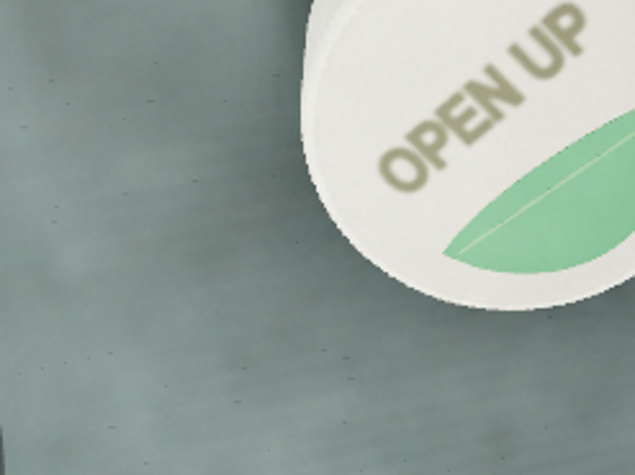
The small white cylinder at x=446, y=91 nearer to the lens than the spot at x=556, y=358?
yes
Give the depth of the spot at x=579, y=29 relative to the camera.
0.112 m
Tell me how far into the scene the spot at x=492, y=37 sits, measured from the camera.
0.112 m
What's the camera depth reading for the spot at x=615, y=16?
0.111 m
What's the distance to the spot at x=206, y=368 from the camera position?
0.143 m
Find the distance between the spot at x=173, y=234 and the camera.
0.137 m
What distance separates the spot at x=482, y=422 from the camera?
0.145 m
